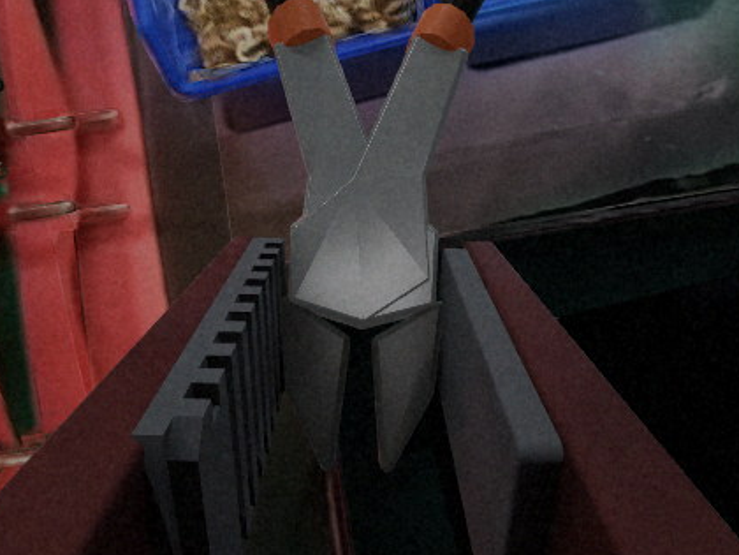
Question: Depth-wise, which is further back, the point at column 238, row 73 or the point at column 343, row 214?
Answer: The point at column 238, row 73

Question: Between the point at column 117, row 196 and the point at column 391, row 346, which is nearer the lens?
Answer: The point at column 391, row 346

Question: what is distance of the point at column 416, row 409 to the camera
A rough figure will do.
Answer: About 7cm

Question: The point at column 391, row 346 is how far from the point at column 238, row 73? A rough figure will do.
Answer: About 20cm

Question: depth of the point at column 354, row 166
A rough figure will do.
Answer: About 7cm

Question: What's the distance to the point at column 134, row 501 from the camera position? A rough figure will do.
Answer: About 3cm

Question: Could you work out the distance between the point at column 416, row 409 and the point at column 134, row 501? A rough figure will do.
Answer: About 4cm

